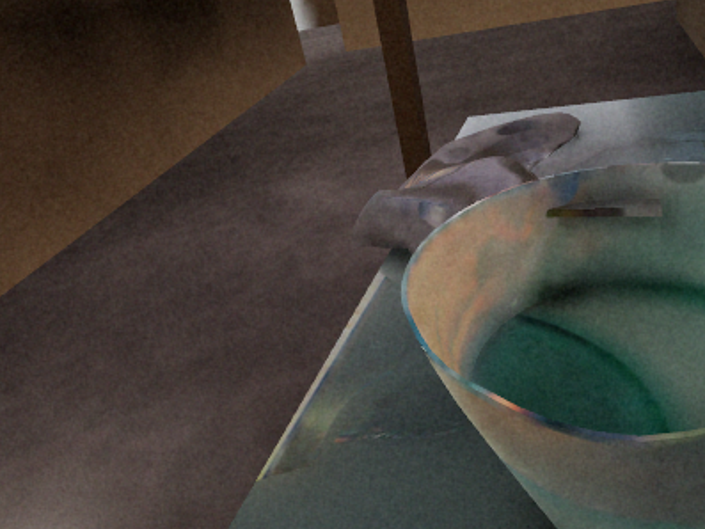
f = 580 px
Q: What depth does the camera see the measuring jug at pixel column 695, row 284 at?
a) 0.086 metres
b) 0.179 metres
A: b
Q: Which one is more distant from the lens: the spot at column 231, row 384 or the spot at column 702, row 455?
a) the spot at column 702, row 455
b) the spot at column 231, row 384
A: b
Q: Which is nearest the camera out of the spot at column 666, row 352 and the spot at column 261, row 355?
a) the spot at column 666, row 352
b) the spot at column 261, row 355
A: a
Q: Tell me the distance between the spot at column 430, row 474 and the measuring jug at pixel column 695, row 284.
a) 0.166 metres
b) 0.109 metres
A: b
Q: Estimate how far from the lens the spot at column 574, row 185 is.
a) 0.118 metres
b) 0.184 metres
A: b
